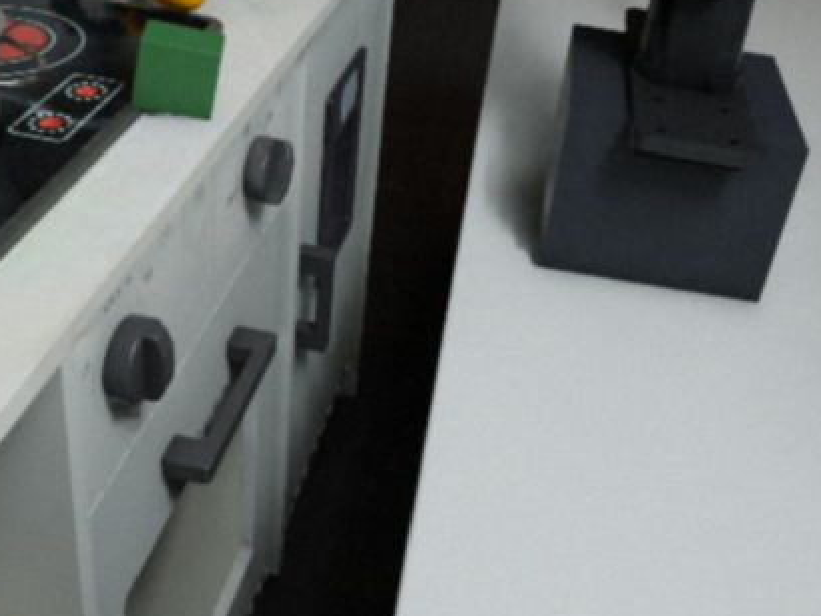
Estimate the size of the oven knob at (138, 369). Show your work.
Real size ~ 3.9 cm
Endpoints: (132, 405), (148, 317)
Apparent size = sqrt((148 - 132)**2 + (405 - 317)**2) = 89 px
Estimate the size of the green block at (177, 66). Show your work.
Real size ~ 4.5 cm
Endpoints: (169, 114), (184, 26)
Apparent size = sqrt((184 - 169)**2 + (114 - 26)**2) = 89 px
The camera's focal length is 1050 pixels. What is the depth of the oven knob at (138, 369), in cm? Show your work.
Depth = focal length * real size / apparent size = 1050 * 3.9 / 89 = 46.0 cm
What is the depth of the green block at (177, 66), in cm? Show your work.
Depth = focal length * real size / apparent size = 1050 * 4.5 / 89 = 53.1 cm
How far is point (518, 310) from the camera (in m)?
0.626
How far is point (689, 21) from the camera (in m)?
0.616
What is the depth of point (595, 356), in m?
0.599
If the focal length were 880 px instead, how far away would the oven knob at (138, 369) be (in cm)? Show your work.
Depth = focal length * real size / apparent size = 880 * 3.9 / 89 = 38.6 cm
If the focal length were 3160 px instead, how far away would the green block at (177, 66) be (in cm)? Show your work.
Depth = focal length * real size / apparent size = 3160 * 4.5 / 89 = 159.8 cm
